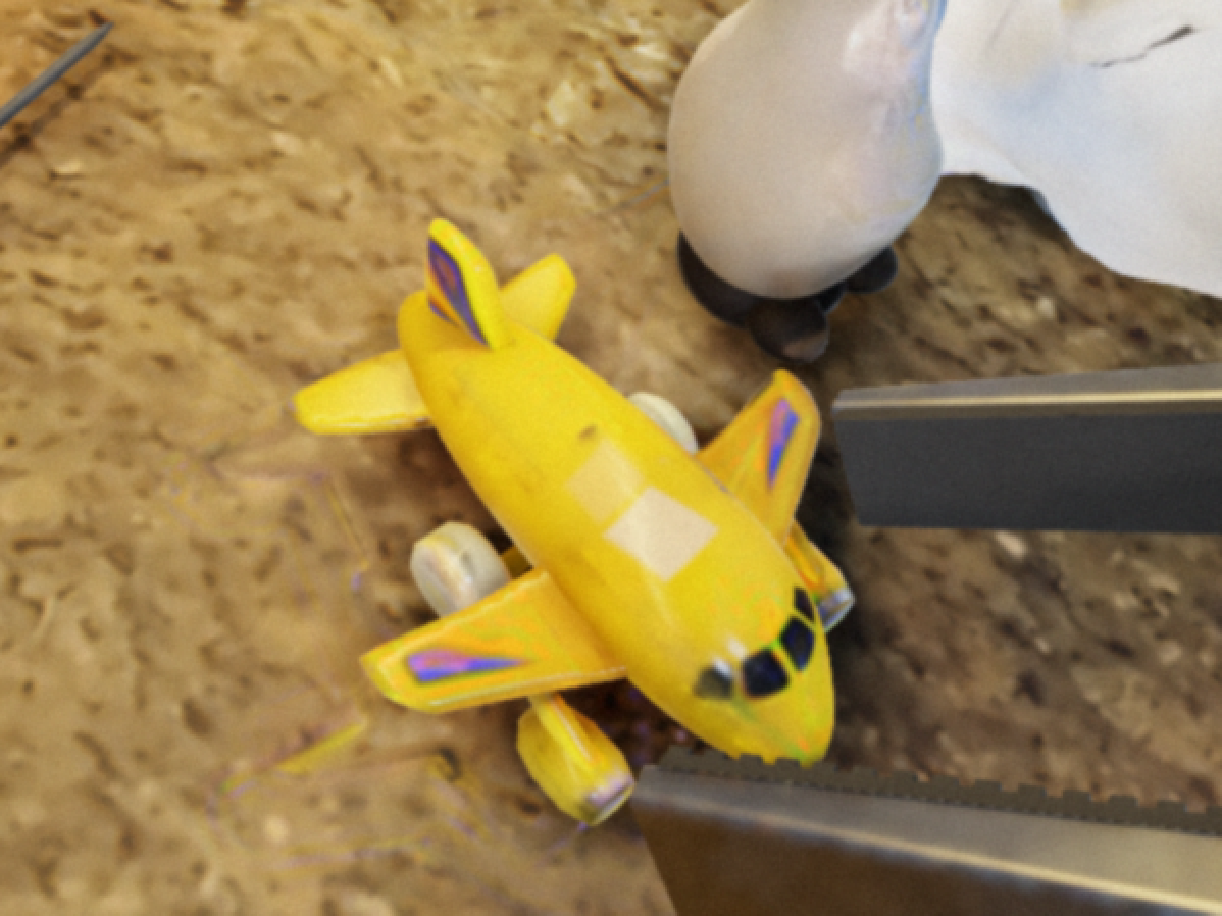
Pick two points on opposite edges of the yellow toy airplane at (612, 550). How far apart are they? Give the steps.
Actual size ~ 12.2 cm
Edge pixels: (336, 373), (834, 693)
Apparent size = sqrt((834 - 336)**2 + (693 - 373)**2) = 592 px
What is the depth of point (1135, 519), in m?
0.175
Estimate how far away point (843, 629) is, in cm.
28.8
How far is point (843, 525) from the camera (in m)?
0.300
